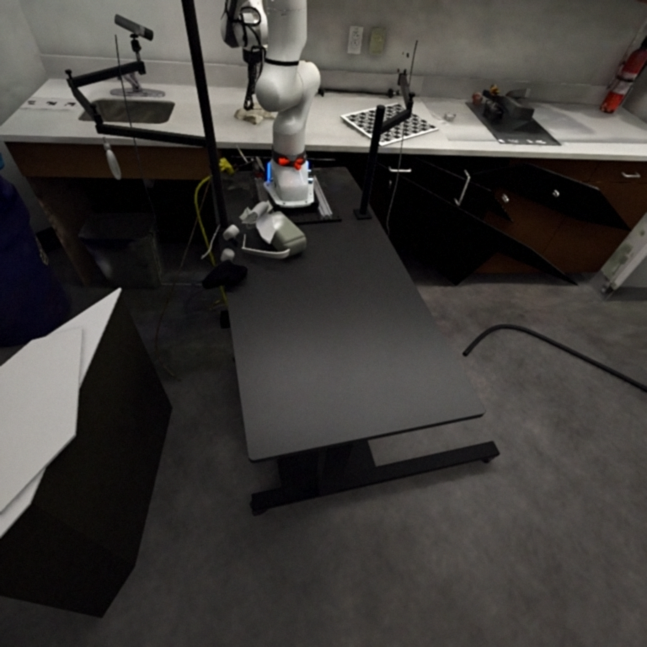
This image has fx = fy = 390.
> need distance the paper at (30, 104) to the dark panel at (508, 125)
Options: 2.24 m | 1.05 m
2.24 m
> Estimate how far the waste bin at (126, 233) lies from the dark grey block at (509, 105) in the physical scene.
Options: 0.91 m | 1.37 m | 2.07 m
2.07 m
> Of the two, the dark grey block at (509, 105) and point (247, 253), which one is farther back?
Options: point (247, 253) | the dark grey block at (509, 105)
the dark grey block at (509, 105)
